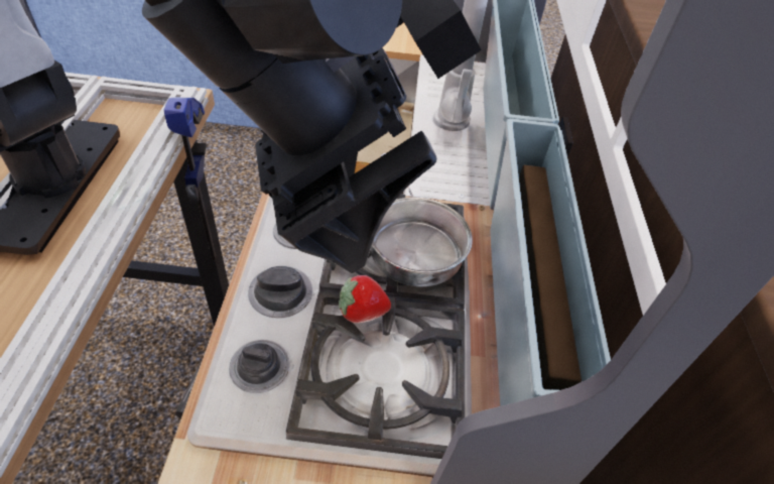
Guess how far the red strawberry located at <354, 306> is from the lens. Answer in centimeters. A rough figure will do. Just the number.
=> 45
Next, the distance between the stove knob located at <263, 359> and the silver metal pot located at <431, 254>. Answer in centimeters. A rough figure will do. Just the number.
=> 19
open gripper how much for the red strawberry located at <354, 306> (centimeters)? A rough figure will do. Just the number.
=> 4
